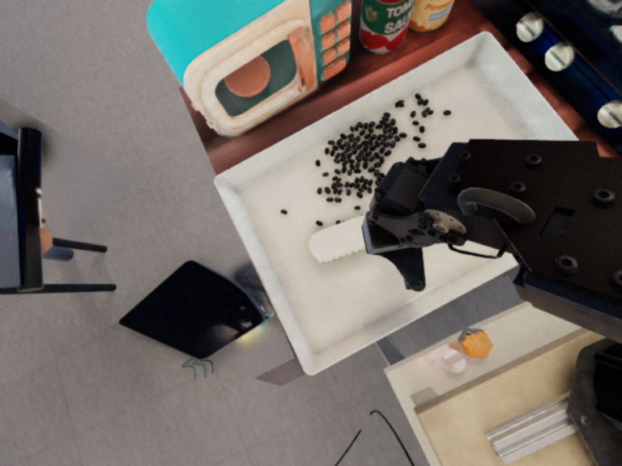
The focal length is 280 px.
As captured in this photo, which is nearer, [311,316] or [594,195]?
[594,195]

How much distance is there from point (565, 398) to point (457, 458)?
0.13m

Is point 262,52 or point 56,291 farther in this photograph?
point 56,291

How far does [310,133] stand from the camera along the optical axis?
347mm

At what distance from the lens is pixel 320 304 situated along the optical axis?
13.05 inches

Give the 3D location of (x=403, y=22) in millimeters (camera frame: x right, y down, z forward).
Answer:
(115, -261, 346)

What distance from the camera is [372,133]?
1.185 ft

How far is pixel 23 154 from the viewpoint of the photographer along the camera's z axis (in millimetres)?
553

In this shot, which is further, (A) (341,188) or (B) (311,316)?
(A) (341,188)

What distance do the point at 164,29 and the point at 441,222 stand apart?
31.8 centimetres

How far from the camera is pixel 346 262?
1.107 feet

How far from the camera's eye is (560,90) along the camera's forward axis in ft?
1.14

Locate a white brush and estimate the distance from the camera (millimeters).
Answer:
[336,243], 316 millimeters

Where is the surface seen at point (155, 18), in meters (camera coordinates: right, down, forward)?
(-0.155, -0.215, 0.279)

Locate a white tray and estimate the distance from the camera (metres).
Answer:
(330, 294), 0.333 metres

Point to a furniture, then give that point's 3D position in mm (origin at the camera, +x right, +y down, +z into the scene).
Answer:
(37, 241), at (-523, 16, 534)

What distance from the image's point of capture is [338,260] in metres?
0.34

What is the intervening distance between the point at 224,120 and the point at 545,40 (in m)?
0.39

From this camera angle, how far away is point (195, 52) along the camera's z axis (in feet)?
0.86

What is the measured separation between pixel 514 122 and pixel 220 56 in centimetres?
35.1
